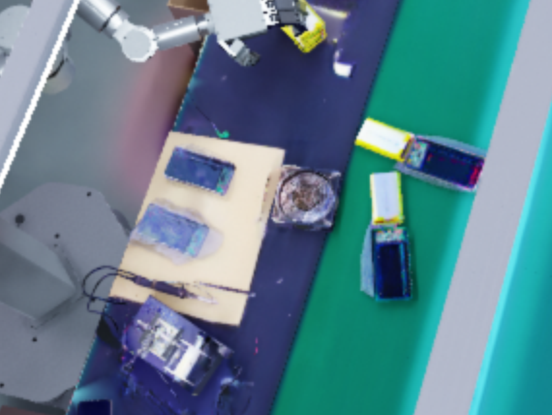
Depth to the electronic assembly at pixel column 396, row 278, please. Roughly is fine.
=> 1.8 m
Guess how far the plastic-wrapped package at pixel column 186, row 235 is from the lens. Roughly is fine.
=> 1.9 m
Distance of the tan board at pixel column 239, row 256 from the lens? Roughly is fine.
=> 1.8 m
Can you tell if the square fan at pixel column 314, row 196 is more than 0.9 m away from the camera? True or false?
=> true
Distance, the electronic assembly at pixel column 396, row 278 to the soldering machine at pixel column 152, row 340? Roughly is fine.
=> 0.5 m
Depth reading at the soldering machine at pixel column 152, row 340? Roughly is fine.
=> 1.7 m
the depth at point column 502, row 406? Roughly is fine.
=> 1.7 m
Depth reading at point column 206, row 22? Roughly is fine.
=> 1.7 m
